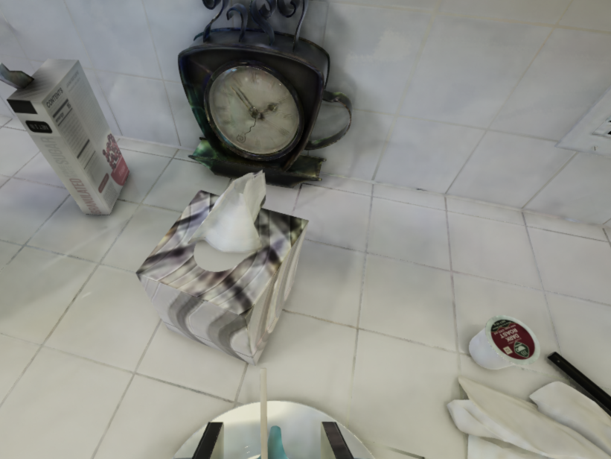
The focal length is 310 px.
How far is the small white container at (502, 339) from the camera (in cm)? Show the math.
True size ≈ 5.0 cm
Edge pixels: (499, 315), (507, 366)
Size in the image = √((507 − 499)² + (366 − 315)²) = 52 px
Depth = focal length × true size ÷ size in the image = 310 × 5.0 ÷ 52 = 29.8 cm
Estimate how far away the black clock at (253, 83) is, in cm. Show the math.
True size ≈ 18.1 cm
Edge pixels: (181, 82), (326, 85)
Size in the image = √((326 − 181)² + (85 − 82)²) = 145 px
Depth = focal length × true size ÷ size in the image = 310 × 18.1 ÷ 145 = 38.7 cm
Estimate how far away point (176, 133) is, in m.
0.516
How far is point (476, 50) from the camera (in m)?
0.329
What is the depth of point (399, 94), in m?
0.383
